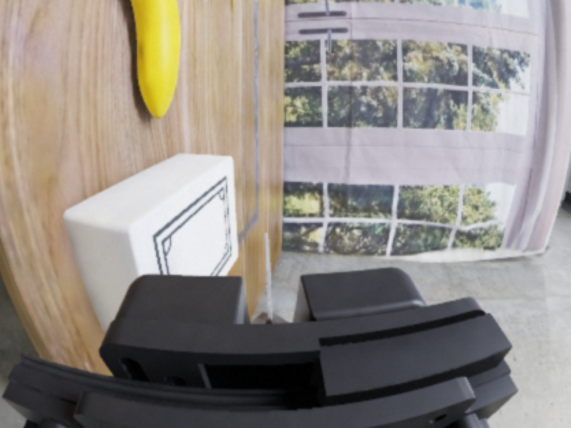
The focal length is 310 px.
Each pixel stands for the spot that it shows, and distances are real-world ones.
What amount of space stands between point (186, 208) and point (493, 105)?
2.742 feet

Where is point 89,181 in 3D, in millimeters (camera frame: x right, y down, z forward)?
(-134, -19, 180)

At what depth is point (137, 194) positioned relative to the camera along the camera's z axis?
190 mm

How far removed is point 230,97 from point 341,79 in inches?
16.73

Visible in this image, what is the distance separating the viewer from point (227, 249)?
303mm

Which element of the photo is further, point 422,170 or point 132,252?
point 422,170

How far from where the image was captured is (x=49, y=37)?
0.388 ft

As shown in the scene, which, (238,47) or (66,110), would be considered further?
(238,47)

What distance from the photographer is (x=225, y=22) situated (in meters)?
0.351

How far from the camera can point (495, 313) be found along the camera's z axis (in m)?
0.640

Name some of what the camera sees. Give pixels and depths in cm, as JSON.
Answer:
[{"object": "yellow banana", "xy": [156, 51], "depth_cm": 19.0}]

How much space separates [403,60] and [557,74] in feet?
1.634

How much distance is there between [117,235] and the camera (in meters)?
0.152

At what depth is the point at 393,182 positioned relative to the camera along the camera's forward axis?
0.808 meters

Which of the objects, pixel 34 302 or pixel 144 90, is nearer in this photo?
pixel 34 302

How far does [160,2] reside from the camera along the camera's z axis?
172 mm

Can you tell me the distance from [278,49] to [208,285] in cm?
72.8

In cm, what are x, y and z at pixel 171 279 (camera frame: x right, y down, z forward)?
(-1.9, 1.1, 4.8)
